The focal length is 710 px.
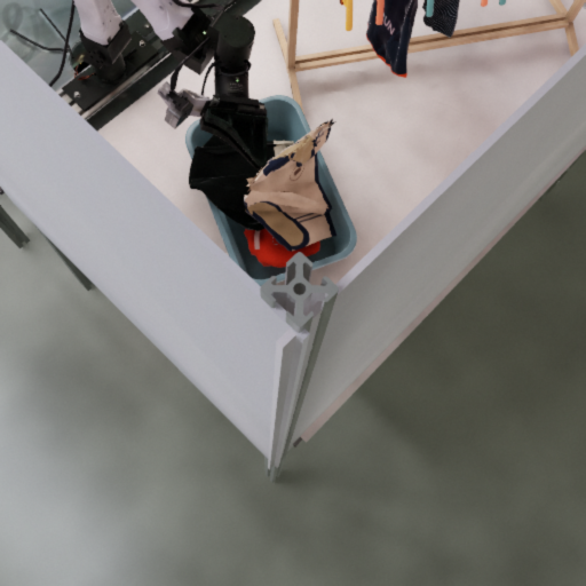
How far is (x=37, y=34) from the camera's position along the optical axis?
149.3cm

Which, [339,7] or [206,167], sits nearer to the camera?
[206,167]

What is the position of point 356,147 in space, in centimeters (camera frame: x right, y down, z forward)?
(12.9, -29.5, 144.6)

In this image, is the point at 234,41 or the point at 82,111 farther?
the point at 82,111

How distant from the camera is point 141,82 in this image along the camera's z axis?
1470mm

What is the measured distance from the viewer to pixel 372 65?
59.27 inches

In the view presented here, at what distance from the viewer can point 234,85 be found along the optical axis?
1169 millimetres

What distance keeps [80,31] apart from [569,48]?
995 mm

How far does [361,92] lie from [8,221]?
3.588 ft

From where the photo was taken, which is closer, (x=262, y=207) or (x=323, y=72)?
(x=262, y=207)

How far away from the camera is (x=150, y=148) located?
56.18 inches

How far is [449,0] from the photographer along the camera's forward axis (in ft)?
3.762

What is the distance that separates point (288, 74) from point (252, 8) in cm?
21.1

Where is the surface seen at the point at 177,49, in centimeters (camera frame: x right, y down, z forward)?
(-19.0, -40.1, 117.9)

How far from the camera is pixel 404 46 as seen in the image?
1193mm

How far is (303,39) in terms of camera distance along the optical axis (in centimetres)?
151.9

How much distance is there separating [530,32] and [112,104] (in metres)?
0.879
